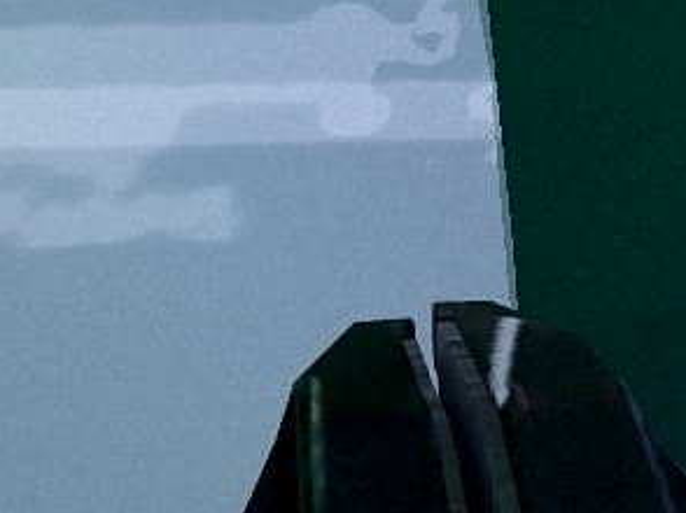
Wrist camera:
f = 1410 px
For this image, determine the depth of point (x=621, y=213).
158 millimeters.
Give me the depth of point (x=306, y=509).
73 millimeters.
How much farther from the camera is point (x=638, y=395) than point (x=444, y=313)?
46 millimeters.
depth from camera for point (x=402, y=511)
72 millimeters.
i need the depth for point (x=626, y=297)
156 millimeters.
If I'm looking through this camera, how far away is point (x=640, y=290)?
156 millimeters.
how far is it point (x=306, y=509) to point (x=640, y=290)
90 millimeters.
